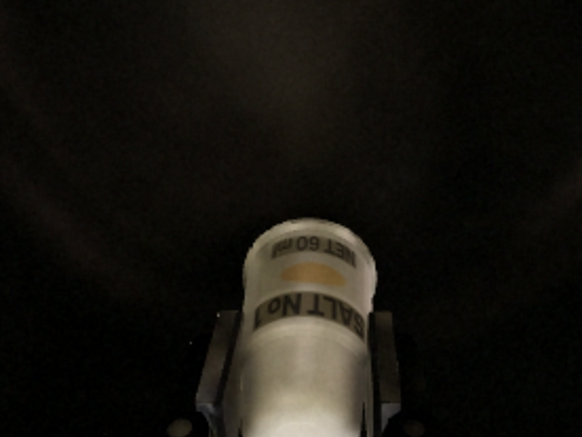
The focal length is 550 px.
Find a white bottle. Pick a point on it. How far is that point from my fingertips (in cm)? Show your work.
Where the fingertips would meet: at (306, 331), depth ≈ 16.2 cm
White bottle: at (304, 343), depth ≈ 13.5 cm
Ahead = object depth − fingertip depth = 13.5 − 16.2 = -2.7 cm
Right of the fingertips ≈ 0.1 cm
Down from the fingertips ≈ -0.1 cm
Total distance = √(ahead² + right² + down²) = √((-2.7)² + 0.1² + (-0.1)²) = 2.7 cm
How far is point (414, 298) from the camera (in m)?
0.207
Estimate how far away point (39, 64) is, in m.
0.165
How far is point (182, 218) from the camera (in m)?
0.192
